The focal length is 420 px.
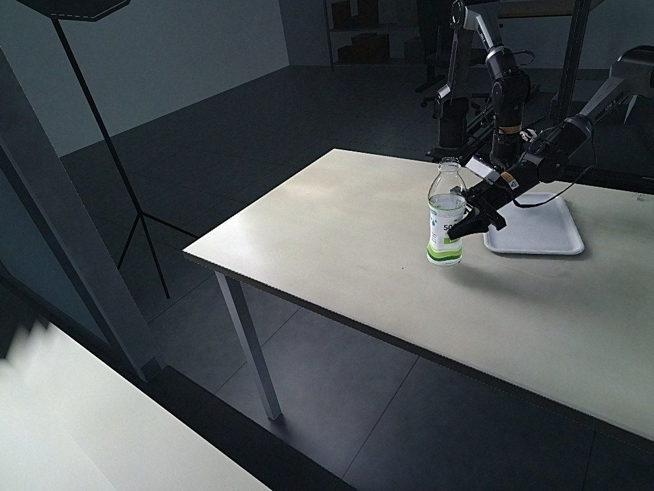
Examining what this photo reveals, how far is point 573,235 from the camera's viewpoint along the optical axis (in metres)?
0.909

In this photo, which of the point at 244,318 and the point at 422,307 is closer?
the point at 422,307

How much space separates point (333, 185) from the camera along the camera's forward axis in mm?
1284

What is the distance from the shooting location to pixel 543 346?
692 millimetres

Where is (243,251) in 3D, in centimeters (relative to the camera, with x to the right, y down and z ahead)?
(-21.0, 1.5, 104.6)

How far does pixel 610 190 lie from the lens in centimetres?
105.5

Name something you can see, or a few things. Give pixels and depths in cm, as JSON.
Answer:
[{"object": "clear bottle", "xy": [442, 191], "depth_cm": 77.1}]

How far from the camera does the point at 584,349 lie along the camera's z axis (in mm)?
677

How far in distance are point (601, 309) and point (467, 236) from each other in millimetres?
312

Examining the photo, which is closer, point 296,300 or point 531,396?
point 531,396

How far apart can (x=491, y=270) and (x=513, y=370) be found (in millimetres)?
253

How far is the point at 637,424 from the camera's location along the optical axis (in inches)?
22.33

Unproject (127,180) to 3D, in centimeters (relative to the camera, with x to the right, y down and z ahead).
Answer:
(-98.8, -32.1, 206.5)

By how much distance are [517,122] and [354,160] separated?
596mm

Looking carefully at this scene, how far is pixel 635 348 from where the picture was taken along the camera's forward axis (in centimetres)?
66.6

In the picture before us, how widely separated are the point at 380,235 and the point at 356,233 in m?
0.061

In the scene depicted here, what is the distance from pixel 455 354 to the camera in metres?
0.702

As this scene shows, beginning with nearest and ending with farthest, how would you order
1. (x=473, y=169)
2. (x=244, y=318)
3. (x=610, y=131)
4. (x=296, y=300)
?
(x=473, y=169), (x=296, y=300), (x=244, y=318), (x=610, y=131)
